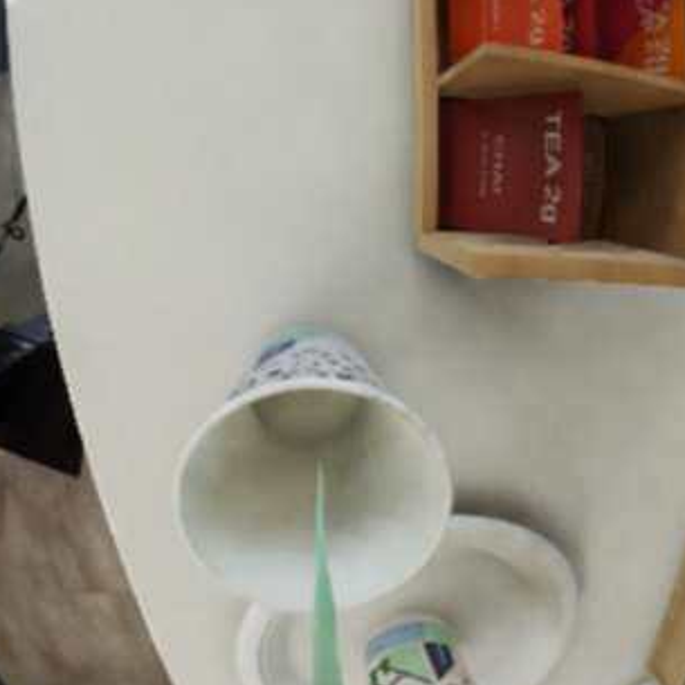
Of the spot at (x=414, y=603) and the green tea bag at (x=322, y=627), the one in front from the camera's view is the green tea bag at (x=322, y=627).
The spot at (x=10, y=600) appears at a camera distance of 52.0 inches.
Seen from the camera, the spot at (x=605, y=162) lies at a depth of 9.5 inches.
The spot at (x=12, y=394) sits 25.9 inches from the camera.
Between the spot at (x=562, y=268) and the spot at (x=629, y=144), the object deeper in the scene is the spot at (x=629, y=144).
